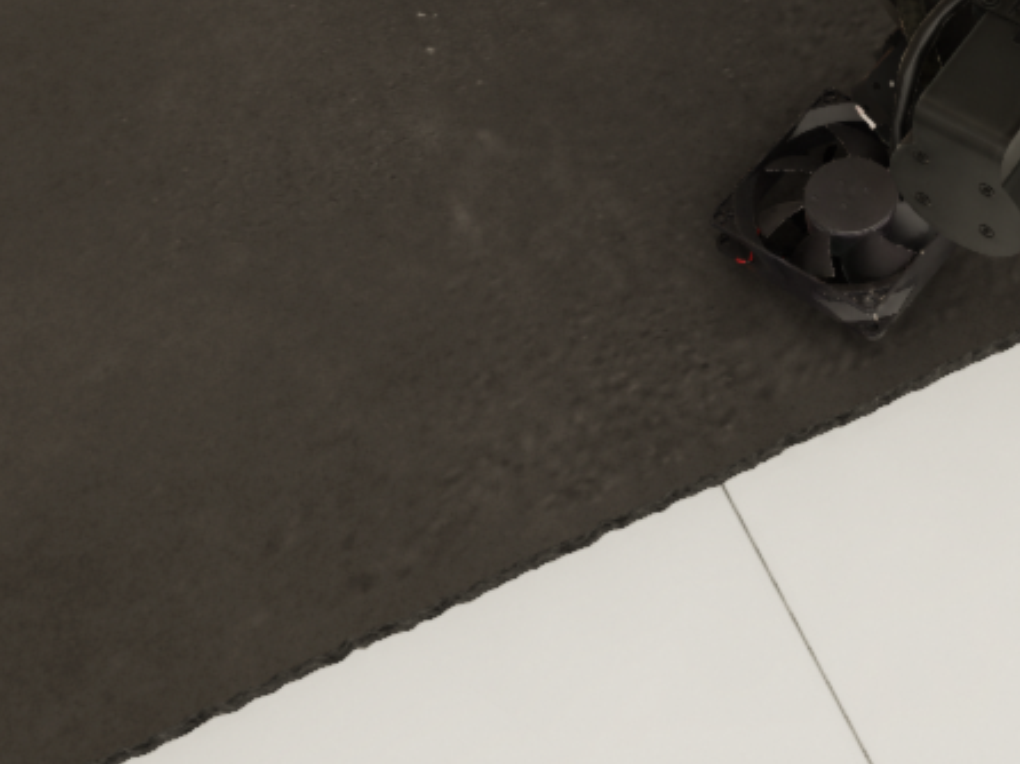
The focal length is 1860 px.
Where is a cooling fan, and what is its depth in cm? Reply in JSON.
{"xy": [881, 227], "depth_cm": 81.8}
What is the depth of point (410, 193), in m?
0.900
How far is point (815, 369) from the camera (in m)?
0.823
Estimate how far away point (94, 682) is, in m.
0.765
